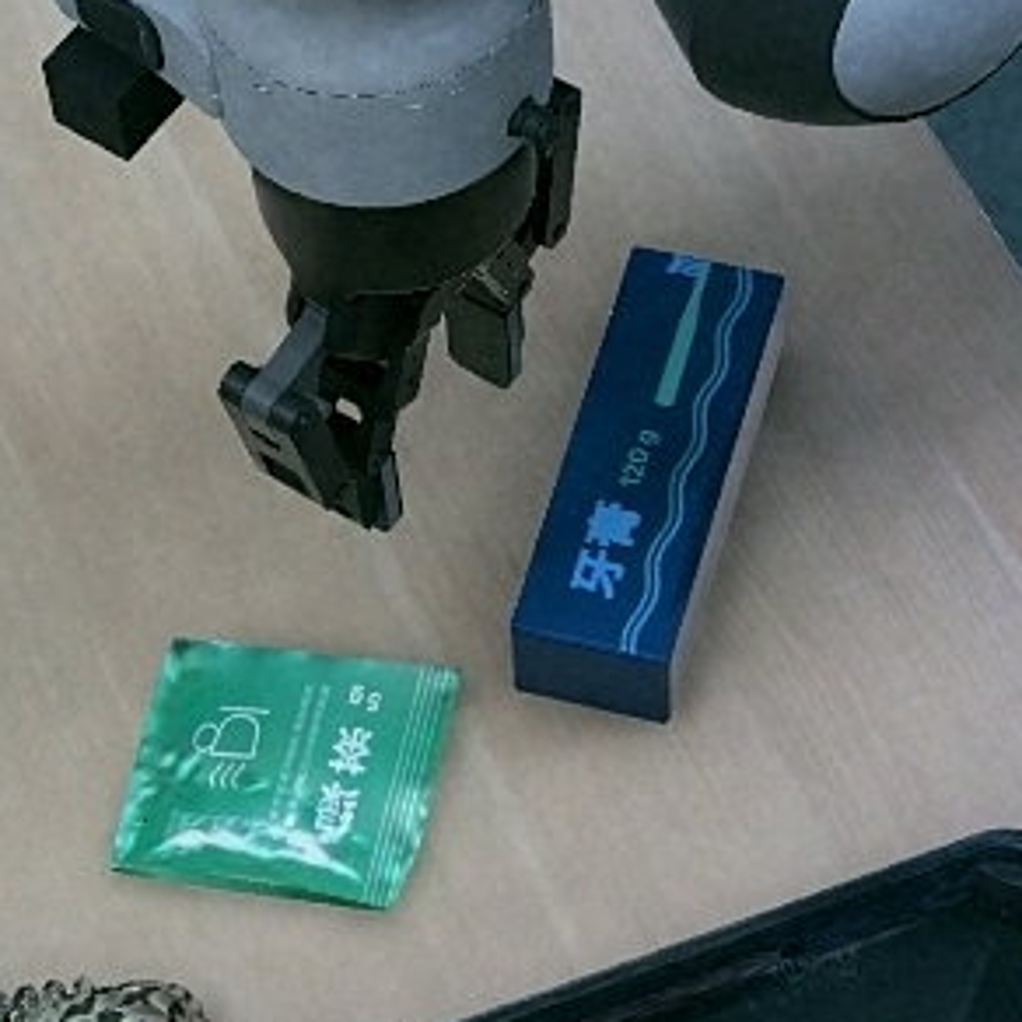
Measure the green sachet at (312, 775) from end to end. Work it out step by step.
Actual span ≈ 9.8 cm
Edge pixels: (137, 749), (433, 793)
Span in pixels = √((433 − 137)² + (793 − 749)²) = 299 px
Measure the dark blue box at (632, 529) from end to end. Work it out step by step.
Actual span ≈ 15.9 cm
Edge pixels: (580, 703), (712, 263)
Span in pixels = √((712 − 580)² + (703 − 263)²) = 459 px
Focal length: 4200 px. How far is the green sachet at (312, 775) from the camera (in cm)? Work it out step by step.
Depth = focal length × actual span / span in pixels = 4200 × 9.8 / 299 = 137.7 cm
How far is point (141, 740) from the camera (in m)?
1.364
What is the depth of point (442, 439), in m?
1.416
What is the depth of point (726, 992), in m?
1.290
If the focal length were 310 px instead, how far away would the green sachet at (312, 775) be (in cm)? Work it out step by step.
Depth = focal length × actual span / span in pixels = 310 × 9.8 / 299 = 10.2 cm
